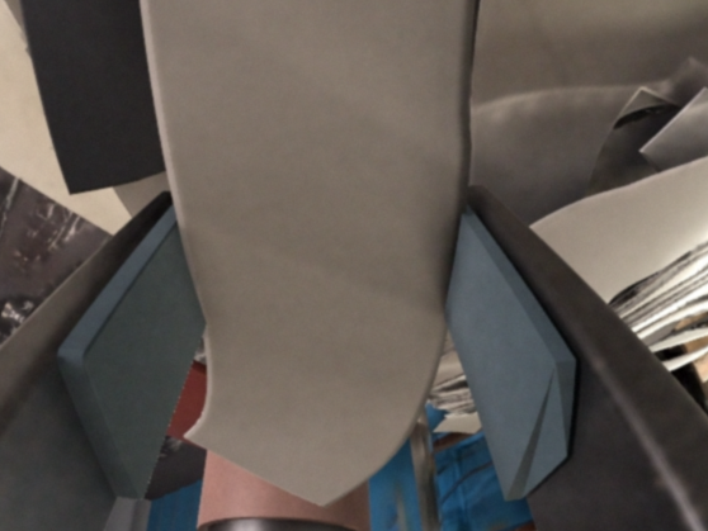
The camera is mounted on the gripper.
the spot at (103,119) further from lens than the spot at (198,373)
Yes or no? no
How far is the spot at (343,397) from me, looking through this camera? The camera is 0.098 m from the spot at (343,397).
Could you tell me how far apart the spot at (103,119) and the spot at (343,397) really are? About 0.092 m, straight-line.
